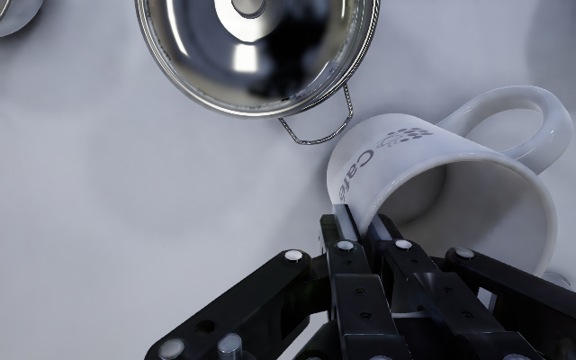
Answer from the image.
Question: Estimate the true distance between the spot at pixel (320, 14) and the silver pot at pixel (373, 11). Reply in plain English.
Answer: My estimate is 25mm.

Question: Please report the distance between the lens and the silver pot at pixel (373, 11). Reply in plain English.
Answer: I'd say 146mm.

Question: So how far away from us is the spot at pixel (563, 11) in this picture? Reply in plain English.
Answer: Roughly 211mm.

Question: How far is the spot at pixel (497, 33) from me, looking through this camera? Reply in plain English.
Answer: Looks like 214mm.

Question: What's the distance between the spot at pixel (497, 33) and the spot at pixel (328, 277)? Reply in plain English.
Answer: 194mm or so.

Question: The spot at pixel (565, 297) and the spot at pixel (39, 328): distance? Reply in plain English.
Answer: I'd say 346mm.

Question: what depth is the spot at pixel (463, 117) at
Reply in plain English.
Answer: Estimated at 204mm.

